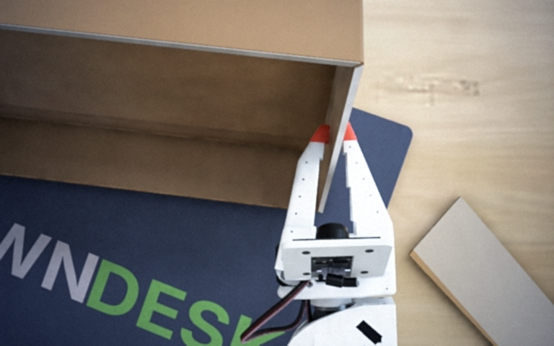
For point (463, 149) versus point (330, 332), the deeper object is point (463, 149).
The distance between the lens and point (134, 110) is 416 mm.
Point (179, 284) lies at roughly 454 mm from the camera.
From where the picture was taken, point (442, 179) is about 449 mm away.
